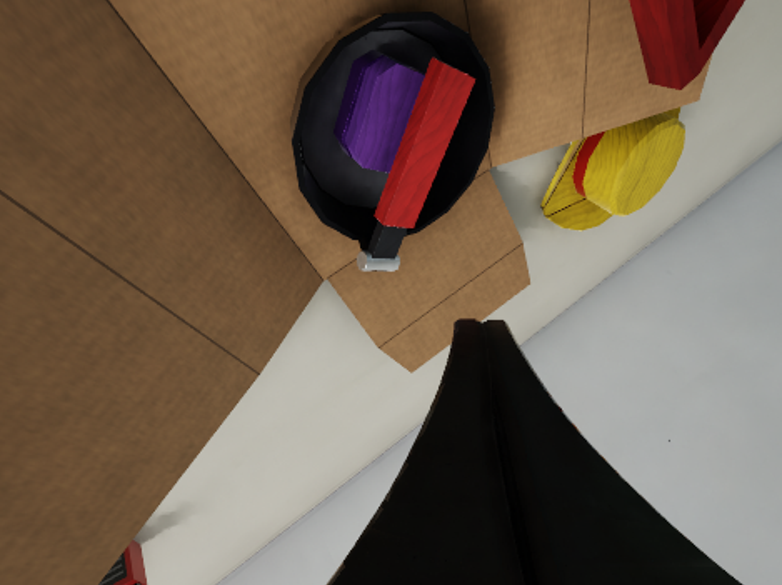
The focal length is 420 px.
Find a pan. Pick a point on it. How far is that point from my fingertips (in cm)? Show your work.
Where the fingertips would meet: at (478, 355), depth: about 10.2 cm
Pan: at (342, 194), depth: about 21.1 cm
Forward = object depth - fingertip depth = 21.1 - 10.2 = 10.9 cm
Right of the fingertips: about -5.8 cm
Down from the fingertips: about -6.6 cm
Straight-line distance = sqrt(forward^2 + right^2 + down^2) = sqrt(10.9^2 + (-5.8)^2 + (-6.6)^2) = 14.0 cm
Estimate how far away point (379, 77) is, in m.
0.165
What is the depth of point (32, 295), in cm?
12.7
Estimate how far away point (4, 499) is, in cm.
13.3
